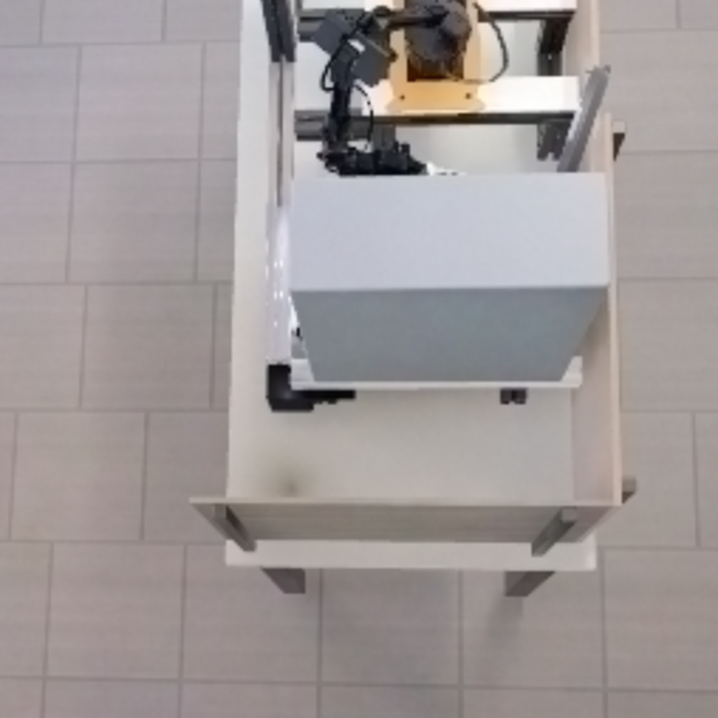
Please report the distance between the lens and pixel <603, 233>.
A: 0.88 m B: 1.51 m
B

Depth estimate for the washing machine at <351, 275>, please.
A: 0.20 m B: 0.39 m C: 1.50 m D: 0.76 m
C

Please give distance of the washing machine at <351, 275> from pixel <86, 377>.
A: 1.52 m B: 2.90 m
A

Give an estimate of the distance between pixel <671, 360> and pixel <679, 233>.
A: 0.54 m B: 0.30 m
B

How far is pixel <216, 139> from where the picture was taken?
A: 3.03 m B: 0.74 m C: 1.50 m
A

